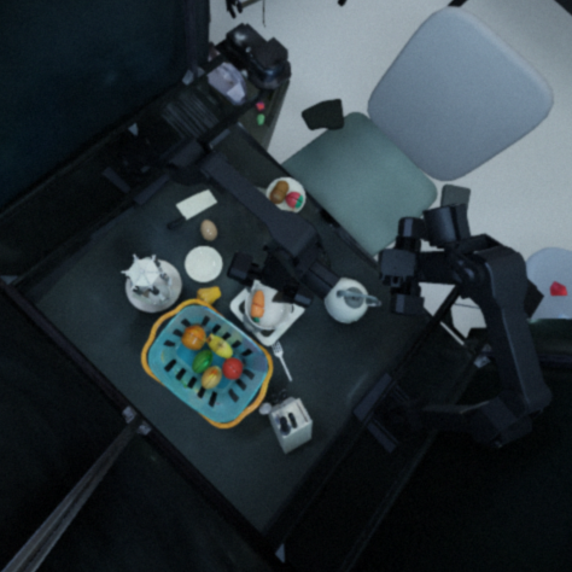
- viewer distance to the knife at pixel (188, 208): 92.6 centimeters
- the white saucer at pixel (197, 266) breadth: 9.7 centimeters
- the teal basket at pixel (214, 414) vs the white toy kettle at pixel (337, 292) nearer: the teal basket
